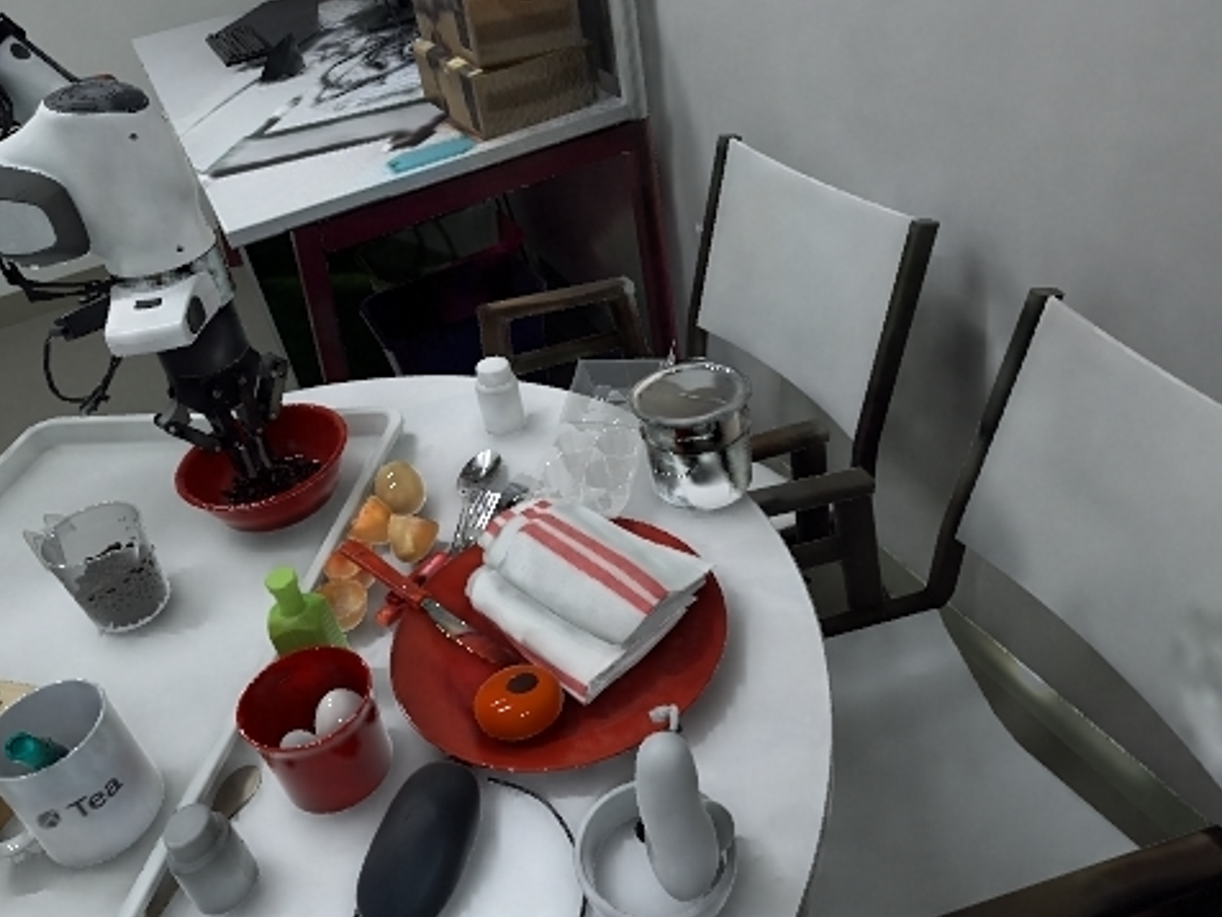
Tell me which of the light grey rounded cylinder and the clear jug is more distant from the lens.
The clear jug
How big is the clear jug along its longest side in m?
0.112 m
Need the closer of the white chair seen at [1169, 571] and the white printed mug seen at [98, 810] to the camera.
The white printed mug
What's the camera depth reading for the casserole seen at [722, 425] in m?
0.828 m
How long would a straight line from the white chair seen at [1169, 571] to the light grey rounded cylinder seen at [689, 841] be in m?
0.594 m
